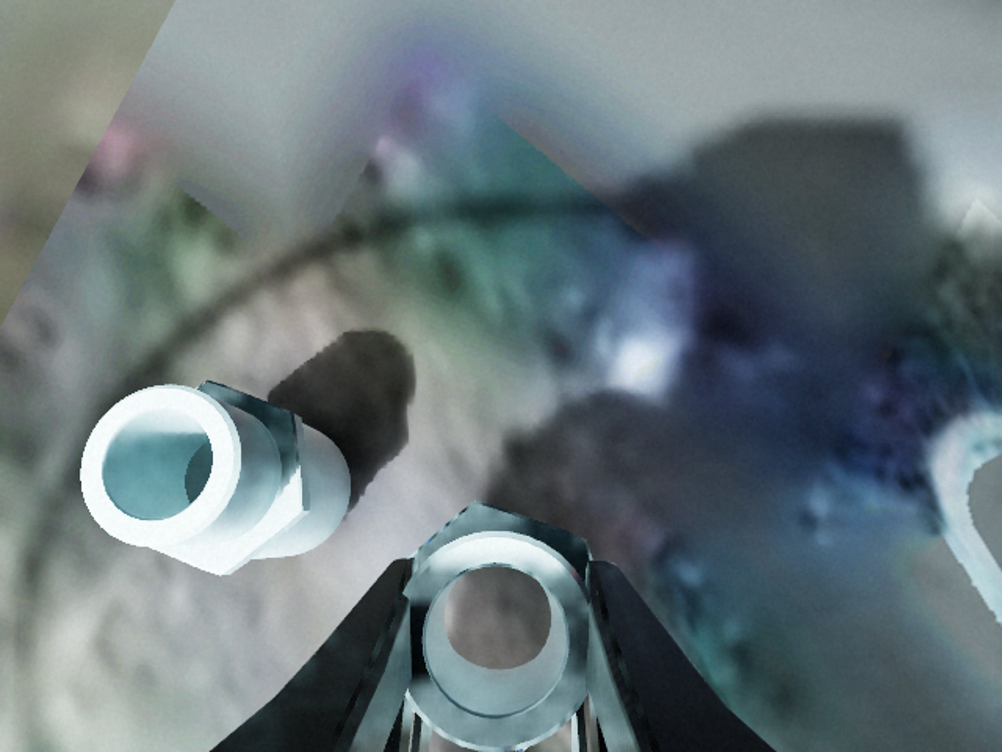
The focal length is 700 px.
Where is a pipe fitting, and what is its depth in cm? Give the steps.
Position in the image: (268, 495)
Opposite edges: (186, 562), (246, 393)
Size in pixels = sqrt((246 - 186)^2 + (562 - 393)^2) = 179 px
Real size ≈ 3.2 cm
Depth = focal length * real size / size in pixels = 700 * 3.2 / 179 = 12.5 cm
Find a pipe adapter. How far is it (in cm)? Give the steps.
Position in the image: (456, 686)
Opposite edges: (410, 623), (588, 629)
Size in pixels = sqrt((588 - 410)^2 + (629 - 623)^2) = 178 px
Real size ≈ 2.1 cm
Depth = focal length * real size / size in pixels = 700 * 2.1 / 178 = 8.3 cm
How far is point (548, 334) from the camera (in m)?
0.175
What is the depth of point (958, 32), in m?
0.191
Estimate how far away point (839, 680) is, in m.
0.155
